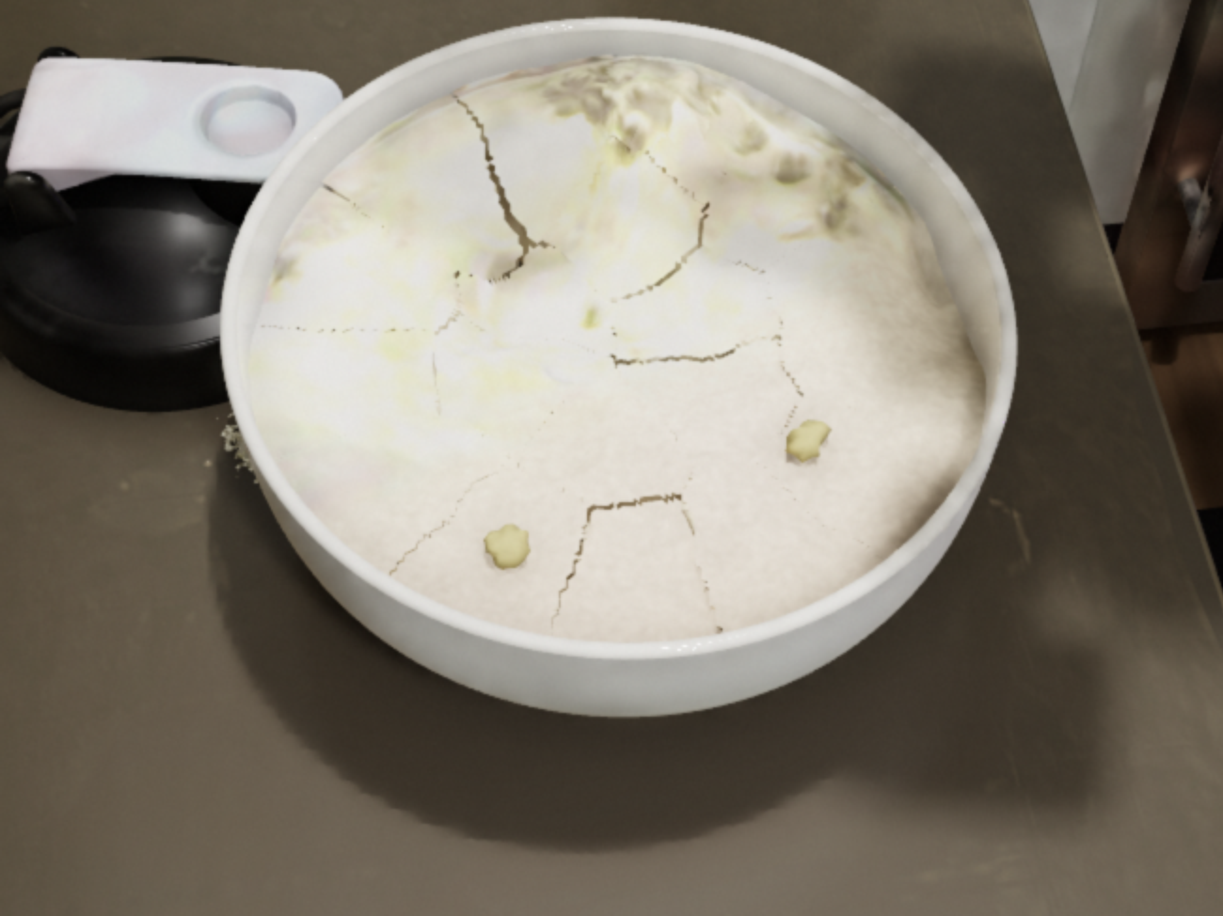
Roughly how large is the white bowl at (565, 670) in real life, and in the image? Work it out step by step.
Real size: about 16.5 cm
Opposite edges: (222, 366), (1015, 366)
Size in the image = 1015 - 222 = 793 px
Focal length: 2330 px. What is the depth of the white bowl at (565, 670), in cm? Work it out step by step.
Depth = focal length * real size / size in the image = 2330 * 16.5 / 793 = 48.5 cm
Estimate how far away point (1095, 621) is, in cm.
52.5
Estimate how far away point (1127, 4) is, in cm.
145.2
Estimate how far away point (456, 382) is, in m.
0.489
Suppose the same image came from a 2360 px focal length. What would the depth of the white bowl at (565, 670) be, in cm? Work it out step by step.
Depth = focal length * real size / size in the image = 2360 * 16.5 / 793 = 49.1 cm
